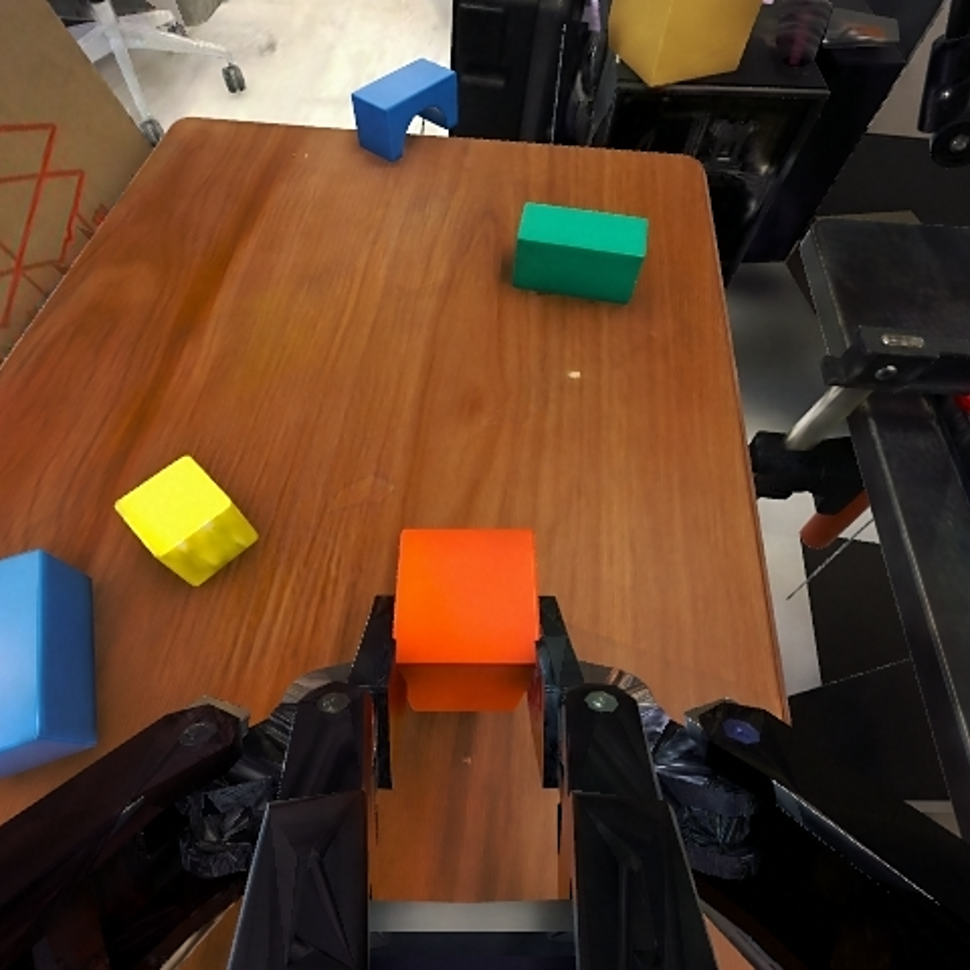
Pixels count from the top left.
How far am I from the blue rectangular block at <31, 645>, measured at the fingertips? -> 13.2 centimetres.
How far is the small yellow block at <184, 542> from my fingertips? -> 10.4 centimetres.
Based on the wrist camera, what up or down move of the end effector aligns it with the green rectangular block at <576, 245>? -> 11.0 centimetres up.
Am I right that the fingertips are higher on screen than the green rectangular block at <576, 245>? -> No.
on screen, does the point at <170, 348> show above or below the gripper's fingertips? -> Above.
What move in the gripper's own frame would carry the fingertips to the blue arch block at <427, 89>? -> 2.1 centimetres to the left, 20.9 centimetres up, 24.7 centimetres forward.
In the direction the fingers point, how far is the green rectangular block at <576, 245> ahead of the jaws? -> 15.2 centimetres.
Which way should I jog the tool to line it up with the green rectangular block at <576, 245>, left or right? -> Right.
